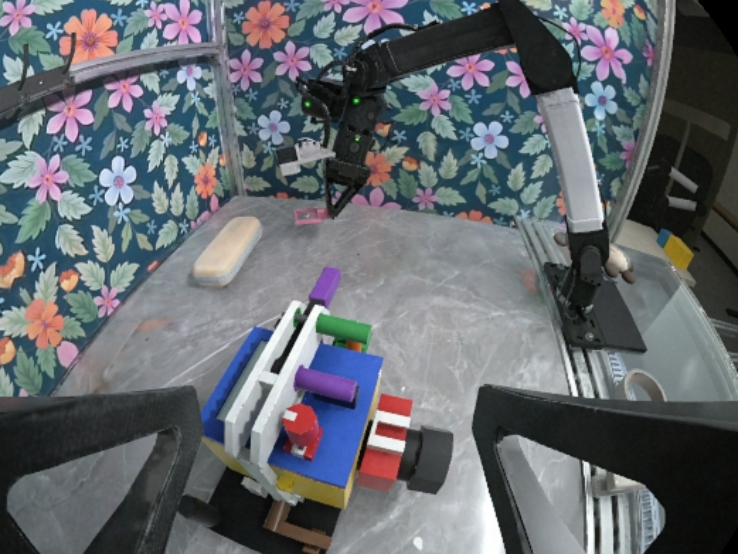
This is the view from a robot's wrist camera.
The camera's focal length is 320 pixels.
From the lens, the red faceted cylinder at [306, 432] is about 150 mm away.
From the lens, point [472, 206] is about 744 mm away.
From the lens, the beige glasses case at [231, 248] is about 480 mm away.
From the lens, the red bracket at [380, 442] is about 194 mm away.
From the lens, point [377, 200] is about 782 mm away.
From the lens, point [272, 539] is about 203 mm away.
